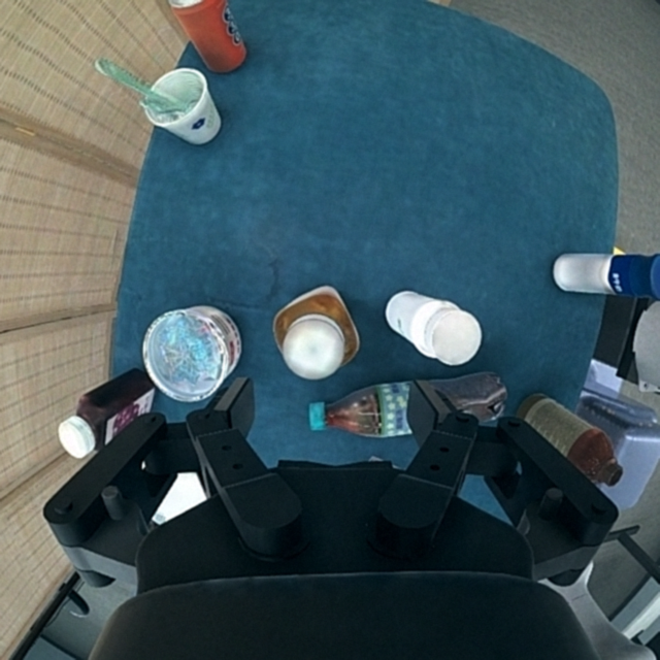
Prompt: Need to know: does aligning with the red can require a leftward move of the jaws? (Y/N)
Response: Y.

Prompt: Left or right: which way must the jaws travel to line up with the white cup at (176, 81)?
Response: Left.

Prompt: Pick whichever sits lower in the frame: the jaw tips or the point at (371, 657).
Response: The point at (371, 657).

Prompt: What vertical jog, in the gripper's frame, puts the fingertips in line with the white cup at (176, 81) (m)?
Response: Up: 0.281 m.

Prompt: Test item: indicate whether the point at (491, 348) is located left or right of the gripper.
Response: Right.

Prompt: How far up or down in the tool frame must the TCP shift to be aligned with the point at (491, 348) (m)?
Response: Down: 0.044 m.

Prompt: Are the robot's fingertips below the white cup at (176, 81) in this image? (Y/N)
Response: Y.

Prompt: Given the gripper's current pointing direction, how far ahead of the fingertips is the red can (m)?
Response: 0.172 m.

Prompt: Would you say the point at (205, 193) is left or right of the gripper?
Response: Left.

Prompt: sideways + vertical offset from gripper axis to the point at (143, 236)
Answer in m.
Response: Left: 0.240 m / up: 0.103 m.

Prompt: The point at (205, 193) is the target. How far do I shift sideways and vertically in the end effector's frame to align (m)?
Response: Left: 0.151 m / up: 0.151 m.

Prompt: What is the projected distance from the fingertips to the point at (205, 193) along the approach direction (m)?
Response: 0.246 m.

